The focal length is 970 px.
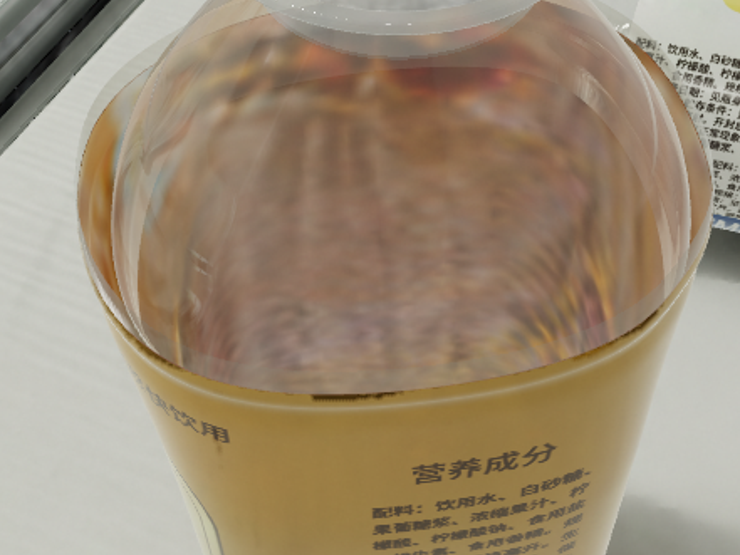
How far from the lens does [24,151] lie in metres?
0.302

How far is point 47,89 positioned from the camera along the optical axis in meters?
0.343

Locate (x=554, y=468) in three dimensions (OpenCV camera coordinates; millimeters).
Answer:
(20, 21, 106)

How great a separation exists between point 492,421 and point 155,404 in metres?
0.035

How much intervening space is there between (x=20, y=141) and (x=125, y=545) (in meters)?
0.142

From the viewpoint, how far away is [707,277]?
0.875 ft

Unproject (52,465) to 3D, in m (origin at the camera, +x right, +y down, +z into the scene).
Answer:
(-0.077, 0.046, 0.237)

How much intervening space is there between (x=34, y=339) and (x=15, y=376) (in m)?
0.012

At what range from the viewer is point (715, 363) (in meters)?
0.250

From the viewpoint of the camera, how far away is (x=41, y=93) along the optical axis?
1.121 ft

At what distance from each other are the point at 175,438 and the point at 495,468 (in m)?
0.034

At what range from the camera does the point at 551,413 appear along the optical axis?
0.097 meters

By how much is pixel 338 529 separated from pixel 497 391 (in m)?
0.030

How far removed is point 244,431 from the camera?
0.095 meters

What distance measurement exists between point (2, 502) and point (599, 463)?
170 mm

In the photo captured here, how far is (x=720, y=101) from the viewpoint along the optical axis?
0.746ft

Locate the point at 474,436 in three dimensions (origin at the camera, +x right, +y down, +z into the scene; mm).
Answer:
(11, 16, 98)

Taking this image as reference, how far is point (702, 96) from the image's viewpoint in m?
0.228
